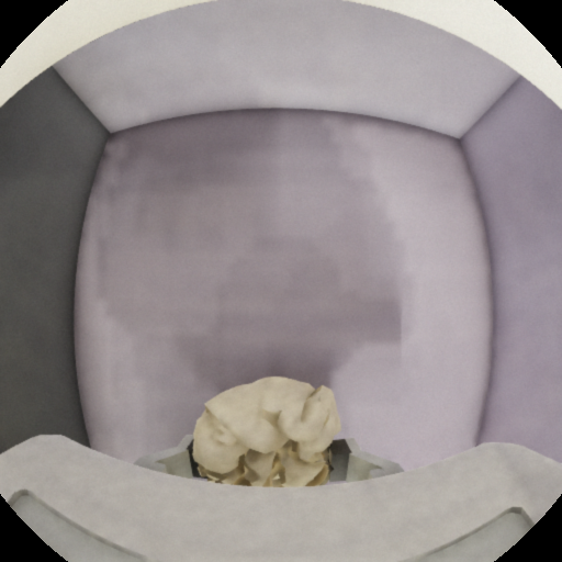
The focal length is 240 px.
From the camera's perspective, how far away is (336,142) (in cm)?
17.0

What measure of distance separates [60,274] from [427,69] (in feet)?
1.065

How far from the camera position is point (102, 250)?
0.159 meters

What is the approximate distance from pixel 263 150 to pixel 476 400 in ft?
0.906

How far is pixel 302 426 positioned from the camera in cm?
8.4

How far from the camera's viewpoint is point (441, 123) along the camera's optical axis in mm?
162

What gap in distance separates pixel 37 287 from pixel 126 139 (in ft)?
0.505

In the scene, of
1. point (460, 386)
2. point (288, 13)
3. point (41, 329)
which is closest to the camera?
point (288, 13)

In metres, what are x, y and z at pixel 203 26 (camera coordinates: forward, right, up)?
(0.087, -0.049, 0.161)

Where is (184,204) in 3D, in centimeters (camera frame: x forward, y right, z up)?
(16.3, -7.1, 5.6)

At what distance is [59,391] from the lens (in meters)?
0.122

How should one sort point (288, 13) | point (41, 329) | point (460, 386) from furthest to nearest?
point (460, 386), point (41, 329), point (288, 13)

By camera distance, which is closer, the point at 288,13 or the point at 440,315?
the point at 288,13

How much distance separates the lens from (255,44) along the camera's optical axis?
0.351ft

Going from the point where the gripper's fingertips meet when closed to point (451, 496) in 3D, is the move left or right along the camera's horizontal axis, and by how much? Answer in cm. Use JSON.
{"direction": "right", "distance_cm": 5.6}

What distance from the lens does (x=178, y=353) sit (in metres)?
0.151

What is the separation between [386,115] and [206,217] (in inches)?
7.19

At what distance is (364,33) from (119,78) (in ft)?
0.598

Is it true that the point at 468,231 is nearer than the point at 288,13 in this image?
No

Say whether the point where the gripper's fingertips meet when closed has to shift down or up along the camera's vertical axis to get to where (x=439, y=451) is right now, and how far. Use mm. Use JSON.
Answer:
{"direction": "down", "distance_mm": 57}

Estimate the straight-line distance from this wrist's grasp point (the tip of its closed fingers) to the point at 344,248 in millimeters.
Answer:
133

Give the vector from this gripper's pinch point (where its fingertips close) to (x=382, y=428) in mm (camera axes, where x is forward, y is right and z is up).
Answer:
(38, 80, -18)

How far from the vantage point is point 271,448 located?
0.262 ft

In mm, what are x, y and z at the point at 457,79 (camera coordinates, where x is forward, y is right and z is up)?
(106, 138, 158)

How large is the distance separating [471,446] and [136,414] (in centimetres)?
29.4

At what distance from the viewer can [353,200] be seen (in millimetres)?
164
